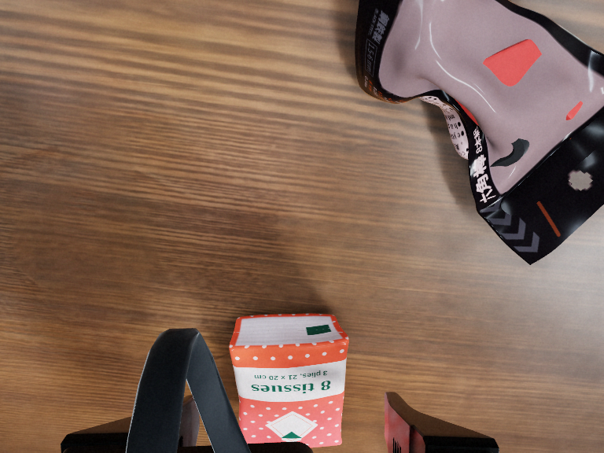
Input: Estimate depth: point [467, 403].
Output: The estimated depth of point [467, 403] from the camera is 26.6 cm.
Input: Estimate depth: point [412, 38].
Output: The estimated depth of point [412, 38] from the camera is 14.4 cm.
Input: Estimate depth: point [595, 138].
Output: The estimated depth of point [595, 138] from the camera is 18.1 cm.
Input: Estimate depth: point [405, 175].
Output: The estimated depth of point [405, 175] from the camera is 20.1 cm.
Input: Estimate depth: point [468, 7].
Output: The estimated depth of point [468, 7] from the camera is 14.6 cm.
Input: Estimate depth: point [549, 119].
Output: The estimated depth of point [549, 119] from the camera is 16.5 cm.
